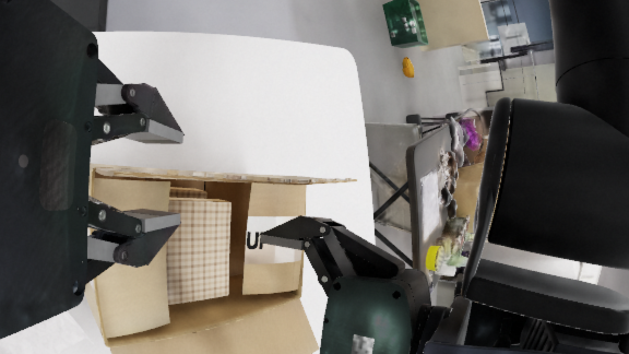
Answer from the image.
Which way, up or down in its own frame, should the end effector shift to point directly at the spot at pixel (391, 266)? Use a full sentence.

For pointing at the spot at pixel (391, 266), the required vertical shift in the gripper's frame is down.

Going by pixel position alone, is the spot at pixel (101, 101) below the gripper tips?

No.

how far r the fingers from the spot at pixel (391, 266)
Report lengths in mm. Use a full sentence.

Distance from the claw tips to the spot at pixel (391, 266) is estimated at 140 mm.

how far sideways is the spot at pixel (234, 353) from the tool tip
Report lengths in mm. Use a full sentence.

The off-center distance of the spot at pixel (234, 353) from the gripper centerline is 13 mm right.

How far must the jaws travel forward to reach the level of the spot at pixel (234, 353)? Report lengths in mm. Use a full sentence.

In the gripper's forward direction, the gap from the tips to the spot at pixel (234, 353) measures 89 mm.

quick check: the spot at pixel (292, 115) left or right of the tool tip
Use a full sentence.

Relative to the end effector, the spot at pixel (292, 115) falls on the right.

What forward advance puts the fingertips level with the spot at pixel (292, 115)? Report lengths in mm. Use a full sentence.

The approach depth from the fingertips to the spot at pixel (292, 115) is about 294 mm.

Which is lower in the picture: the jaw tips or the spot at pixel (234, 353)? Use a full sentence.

The spot at pixel (234, 353) is lower in the picture.

